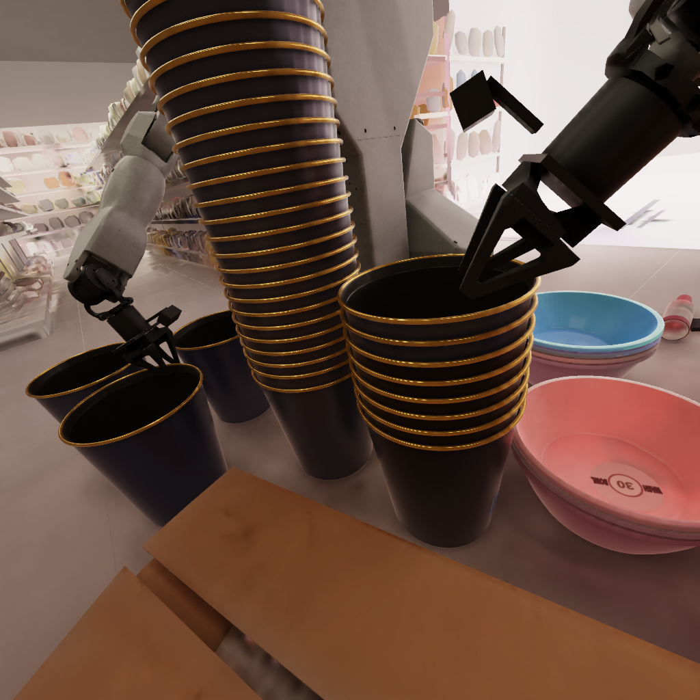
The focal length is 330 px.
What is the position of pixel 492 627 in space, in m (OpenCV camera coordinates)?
(0.136, 0.265, 0.316)

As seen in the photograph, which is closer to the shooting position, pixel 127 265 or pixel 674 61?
pixel 674 61

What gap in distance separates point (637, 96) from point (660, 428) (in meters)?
0.61

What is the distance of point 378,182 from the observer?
76.2 centimetres

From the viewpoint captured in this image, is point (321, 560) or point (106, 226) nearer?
point (321, 560)

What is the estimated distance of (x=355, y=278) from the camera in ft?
1.62

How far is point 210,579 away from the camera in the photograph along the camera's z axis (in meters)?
0.38

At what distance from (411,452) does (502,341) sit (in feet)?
0.60

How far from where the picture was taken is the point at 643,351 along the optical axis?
0.70 meters

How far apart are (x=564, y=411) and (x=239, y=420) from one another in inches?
31.21

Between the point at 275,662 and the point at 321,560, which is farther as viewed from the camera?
the point at 321,560

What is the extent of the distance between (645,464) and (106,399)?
1024mm

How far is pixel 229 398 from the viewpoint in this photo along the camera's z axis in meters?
0.89

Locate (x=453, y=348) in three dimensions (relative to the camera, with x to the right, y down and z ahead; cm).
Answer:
(10.7, -0.2, 34.1)

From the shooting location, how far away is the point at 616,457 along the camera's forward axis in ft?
1.93

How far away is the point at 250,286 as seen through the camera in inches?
19.15

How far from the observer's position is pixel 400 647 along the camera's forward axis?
1.004ft
